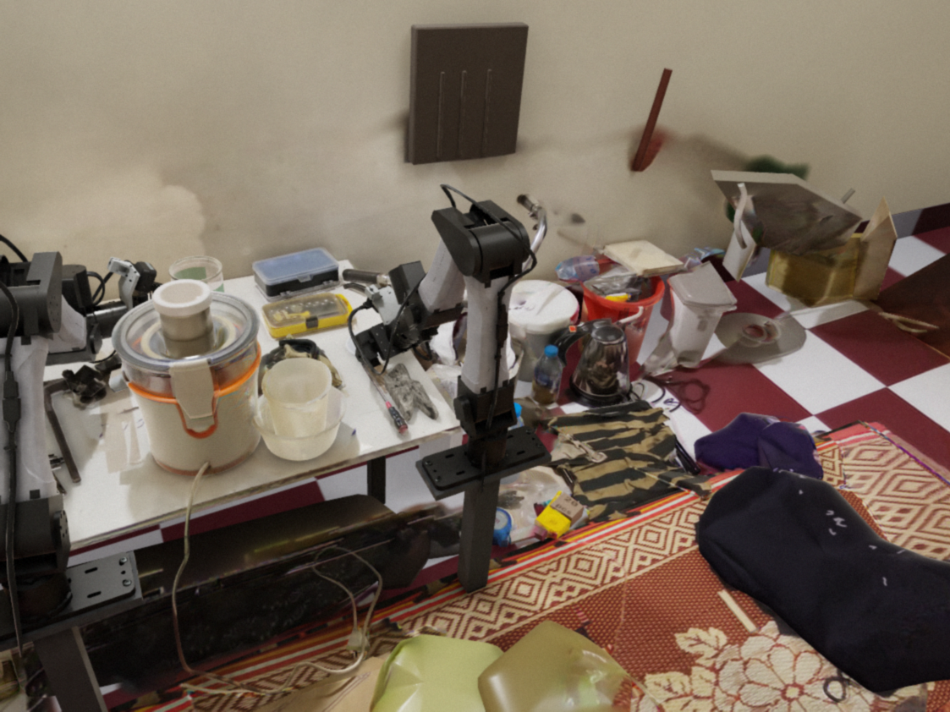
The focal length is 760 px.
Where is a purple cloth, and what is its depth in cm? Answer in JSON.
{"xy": [733, 447], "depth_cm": 174.8}
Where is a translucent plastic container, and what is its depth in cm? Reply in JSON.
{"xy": [302, 405], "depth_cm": 115.7}
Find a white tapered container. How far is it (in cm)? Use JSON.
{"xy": [693, 299], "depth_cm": 198.5}
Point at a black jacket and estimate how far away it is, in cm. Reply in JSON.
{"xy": [892, 623], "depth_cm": 139.5}
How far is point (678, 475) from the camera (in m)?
1.727
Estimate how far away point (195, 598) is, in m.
1.313
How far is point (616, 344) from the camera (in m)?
1.884
